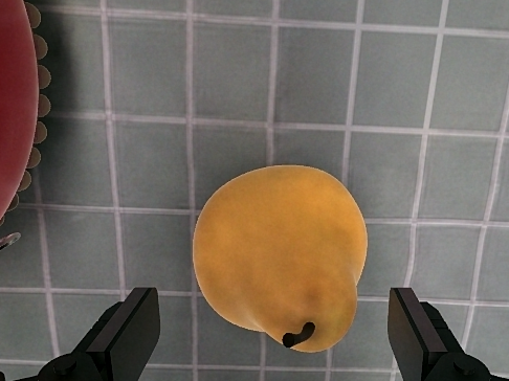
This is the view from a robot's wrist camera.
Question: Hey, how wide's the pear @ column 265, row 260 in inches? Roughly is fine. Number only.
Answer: 3

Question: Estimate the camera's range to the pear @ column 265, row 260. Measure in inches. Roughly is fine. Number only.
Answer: 5

